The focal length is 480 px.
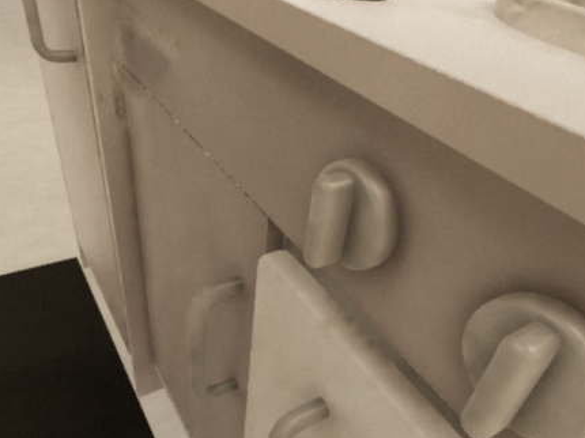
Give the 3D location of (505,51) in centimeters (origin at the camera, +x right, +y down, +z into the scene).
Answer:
(5.8, -4.5, 13.4)

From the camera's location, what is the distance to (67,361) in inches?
24.37

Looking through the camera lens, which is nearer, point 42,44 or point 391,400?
point 391,400

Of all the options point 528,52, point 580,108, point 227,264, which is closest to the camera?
point 580,108

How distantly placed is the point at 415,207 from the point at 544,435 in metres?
0.067

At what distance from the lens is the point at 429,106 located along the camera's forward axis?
0.116 metres

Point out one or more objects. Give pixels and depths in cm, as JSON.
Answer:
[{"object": "oven knob", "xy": [514, 347], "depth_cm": 9.5}]

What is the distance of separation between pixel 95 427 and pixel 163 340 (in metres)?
0.163

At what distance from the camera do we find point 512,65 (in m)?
0.121

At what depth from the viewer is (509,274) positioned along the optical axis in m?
0.117

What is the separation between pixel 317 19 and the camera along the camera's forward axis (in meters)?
0.146

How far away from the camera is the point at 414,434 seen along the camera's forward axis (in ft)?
0.468

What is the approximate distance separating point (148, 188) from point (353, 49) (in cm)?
29.2

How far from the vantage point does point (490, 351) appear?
11.6 centimetres

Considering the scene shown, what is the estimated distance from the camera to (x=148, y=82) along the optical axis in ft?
1.080

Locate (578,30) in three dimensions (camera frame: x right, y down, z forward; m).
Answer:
(0.081, -0.053, 0.140)

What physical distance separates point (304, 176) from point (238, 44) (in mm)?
67

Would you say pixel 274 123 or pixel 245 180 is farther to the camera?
pixel 245 180
